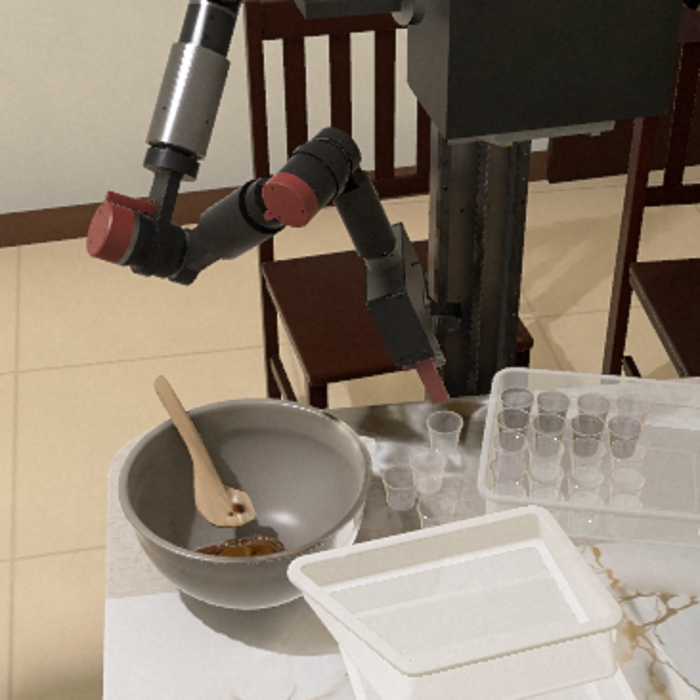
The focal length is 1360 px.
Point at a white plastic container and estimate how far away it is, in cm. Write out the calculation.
Position in the image: (414, 643)
Edges: (340, 646), (600, 581)
Span in pixels = √((600 − 340)² + (646 − 581)²) = 268 px
True span ≈ 25.7 cm
Depth = focal length × true span ÷ span in pixels = 1360 × 25.7 ÷ 268 = 130.4 cm
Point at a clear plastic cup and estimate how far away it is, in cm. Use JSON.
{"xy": [433, 465], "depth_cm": 161.4}
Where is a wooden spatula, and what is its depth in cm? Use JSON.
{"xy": [211, 494], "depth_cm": 145.9}
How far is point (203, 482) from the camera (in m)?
1.46
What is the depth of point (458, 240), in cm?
204.9
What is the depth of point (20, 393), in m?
2.96
